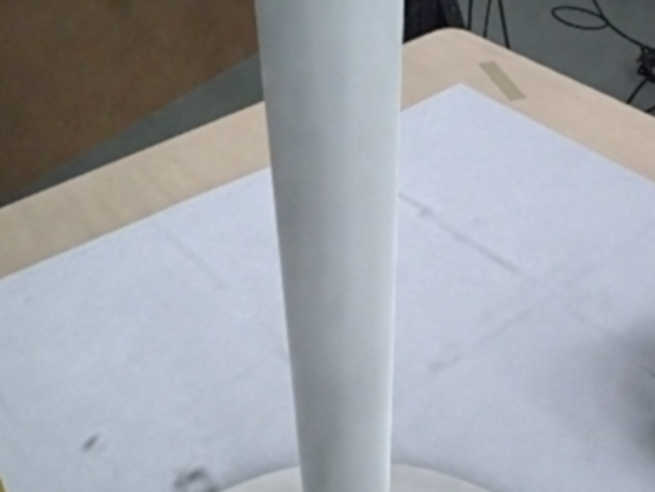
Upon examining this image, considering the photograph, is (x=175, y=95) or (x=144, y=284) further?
(x=175, y=95)

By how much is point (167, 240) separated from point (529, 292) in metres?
0.206

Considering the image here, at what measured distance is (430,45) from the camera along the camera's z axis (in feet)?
2.337

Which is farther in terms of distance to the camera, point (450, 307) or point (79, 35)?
point (79, 35)

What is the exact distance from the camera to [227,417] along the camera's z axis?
1.263 feet

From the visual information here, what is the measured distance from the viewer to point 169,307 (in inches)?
17.45

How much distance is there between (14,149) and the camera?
168.2 centimetres

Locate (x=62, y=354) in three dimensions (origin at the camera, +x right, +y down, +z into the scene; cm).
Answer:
(-13.2, 5.4, 41.9)

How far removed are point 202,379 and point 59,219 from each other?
0.636 feet

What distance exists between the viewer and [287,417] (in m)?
0.384

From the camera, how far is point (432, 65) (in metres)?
0.685

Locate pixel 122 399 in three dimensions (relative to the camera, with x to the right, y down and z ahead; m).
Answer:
(-0.097, 0.072, 0.395)

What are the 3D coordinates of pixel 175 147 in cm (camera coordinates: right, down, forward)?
(-10.8, -7.0, 60.1)

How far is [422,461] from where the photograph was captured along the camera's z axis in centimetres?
36.3

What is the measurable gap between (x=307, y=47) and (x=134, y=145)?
5.890 ft

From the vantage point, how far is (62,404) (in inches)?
15.52

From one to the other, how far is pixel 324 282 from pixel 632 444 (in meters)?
0.287

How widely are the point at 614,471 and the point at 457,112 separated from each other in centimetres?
30.2

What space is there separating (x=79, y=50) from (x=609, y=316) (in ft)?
4.931

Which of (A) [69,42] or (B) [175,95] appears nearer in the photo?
(A) [69,42]

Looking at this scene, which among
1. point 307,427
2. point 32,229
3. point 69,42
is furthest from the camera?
point 69,42

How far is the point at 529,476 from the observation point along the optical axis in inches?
13.97

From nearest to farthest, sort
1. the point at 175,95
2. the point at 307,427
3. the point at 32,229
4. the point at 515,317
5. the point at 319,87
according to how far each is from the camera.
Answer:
the point at 319,87 → the point at 307,427 → the point at 515,317 → the point at 32,229 → the point at 175,95
